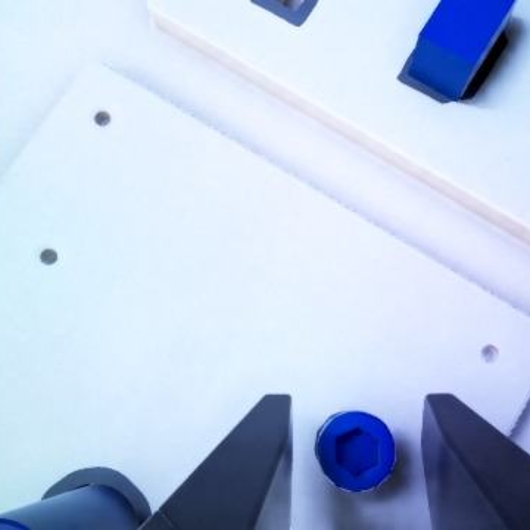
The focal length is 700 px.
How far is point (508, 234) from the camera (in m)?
0.146
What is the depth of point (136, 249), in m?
0.137
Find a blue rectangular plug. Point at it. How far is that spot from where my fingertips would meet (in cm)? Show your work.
Where the fingertips would meet: pixel (357, 423), depth ≈ 10.8 cm
Blue rectangular plug: pixel (463, 46), depth ≈ 12.9 cm
Forward = object depth - fingertip depth = 12.9 - 10.8 = 2.1 cm
Right of the fingertips ≈ 2.1 cm
Down from the fingertips ≈ -6.5 cm
Total distance = √(forward² + right² + down²) = √(2.1² + 2.1² + (-6.5)²) = 7.1 cm
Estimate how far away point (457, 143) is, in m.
0.142
